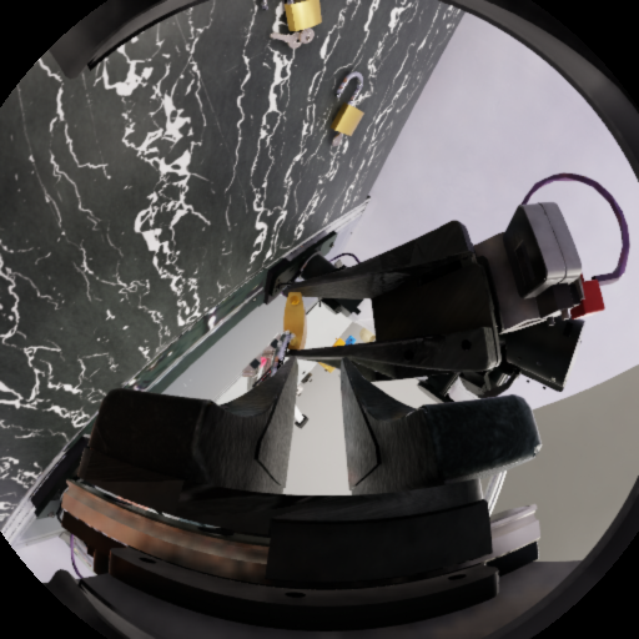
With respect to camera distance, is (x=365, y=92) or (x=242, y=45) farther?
(x=365, y=92)

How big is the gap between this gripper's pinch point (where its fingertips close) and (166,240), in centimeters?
17.8

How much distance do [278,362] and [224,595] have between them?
0.11 metres

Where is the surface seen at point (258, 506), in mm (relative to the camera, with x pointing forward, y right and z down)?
(24, -7, 21)

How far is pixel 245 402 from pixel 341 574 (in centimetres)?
6.3

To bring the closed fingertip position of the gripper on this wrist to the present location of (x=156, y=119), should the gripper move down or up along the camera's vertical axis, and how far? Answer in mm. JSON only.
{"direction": "up", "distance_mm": 148}

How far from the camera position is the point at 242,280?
40.2cm

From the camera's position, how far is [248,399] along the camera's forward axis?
8.0cm

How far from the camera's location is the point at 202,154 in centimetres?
16.9

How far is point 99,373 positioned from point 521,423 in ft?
1.13

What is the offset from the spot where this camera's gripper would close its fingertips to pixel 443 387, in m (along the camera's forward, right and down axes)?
(0.322, 0.242, 0.114)

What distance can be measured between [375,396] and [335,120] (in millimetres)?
321

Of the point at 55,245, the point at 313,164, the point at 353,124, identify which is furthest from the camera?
the point at 313,164

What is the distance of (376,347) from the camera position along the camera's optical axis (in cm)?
14.9

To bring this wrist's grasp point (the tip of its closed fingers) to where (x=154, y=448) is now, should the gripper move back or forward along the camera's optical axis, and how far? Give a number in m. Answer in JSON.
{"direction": "back", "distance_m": 0.113}

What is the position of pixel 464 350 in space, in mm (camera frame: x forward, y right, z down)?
(125, 77, 16)

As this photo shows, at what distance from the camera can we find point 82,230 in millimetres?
121

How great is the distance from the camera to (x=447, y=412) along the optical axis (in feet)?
0.10

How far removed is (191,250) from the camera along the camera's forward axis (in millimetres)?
248

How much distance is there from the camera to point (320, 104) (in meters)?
0.22

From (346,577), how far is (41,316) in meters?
0.24

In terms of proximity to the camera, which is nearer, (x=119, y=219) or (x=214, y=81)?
(x=214, y=81)

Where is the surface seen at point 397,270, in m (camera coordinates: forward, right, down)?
(0.154, 0.048, -0.030)

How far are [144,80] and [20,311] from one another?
17.3 centimetres

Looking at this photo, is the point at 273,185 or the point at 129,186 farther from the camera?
the point at 273,185

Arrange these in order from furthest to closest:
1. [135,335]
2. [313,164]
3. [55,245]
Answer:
1. [313,164]
2. [135,335]
3. [55,245]

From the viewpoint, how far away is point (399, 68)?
252mm
